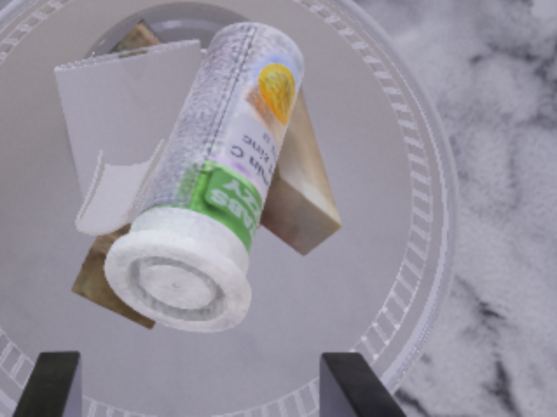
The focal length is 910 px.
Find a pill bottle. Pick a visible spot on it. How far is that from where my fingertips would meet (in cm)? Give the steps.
Where the fingertips would meet: pixel (199, 403), depth ≈ 15.9 cm
Pill bottle: pixel (217, 140), depth ≈ 22.3 cm
Forward = object depth - fingertip depth = 22.3 - 15.9 = 6.4 cm
Right of the fingertips ≈ 0.7 cm
Down from the fingertips ≈ -4.7 cm
Total distance = sqrt(forward^2 + right^2 + down^2) = sqrt(6.4^2 + 0.7^2 + (-4.7)^2) = 8.0 cm
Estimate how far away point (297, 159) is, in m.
0.26
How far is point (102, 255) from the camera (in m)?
0.25
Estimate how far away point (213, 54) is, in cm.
24.9
